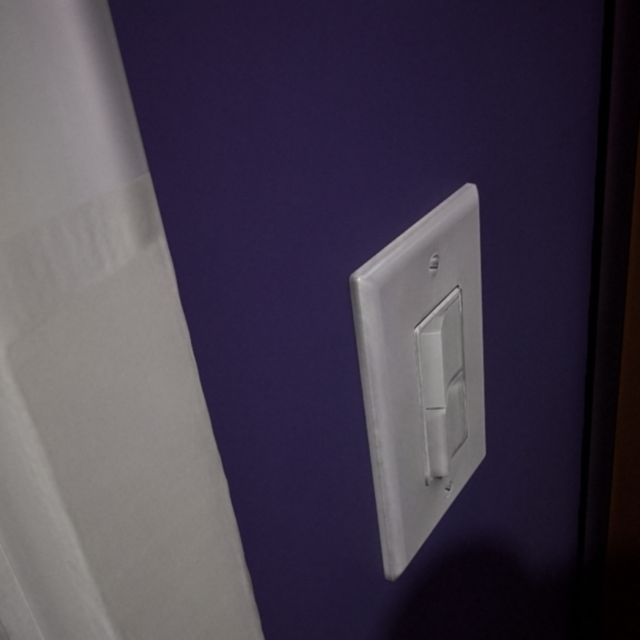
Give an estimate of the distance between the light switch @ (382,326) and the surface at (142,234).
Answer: 11.3 cm
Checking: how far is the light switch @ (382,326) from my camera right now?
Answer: 23.1 cm
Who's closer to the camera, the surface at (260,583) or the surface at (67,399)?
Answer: the surface at (67,399)
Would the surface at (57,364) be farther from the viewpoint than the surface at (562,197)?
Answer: no
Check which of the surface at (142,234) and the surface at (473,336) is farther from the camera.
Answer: the surface at (473,336)
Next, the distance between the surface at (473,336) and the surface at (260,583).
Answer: 12.7 cm
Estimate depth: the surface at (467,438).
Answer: 30.7 cm
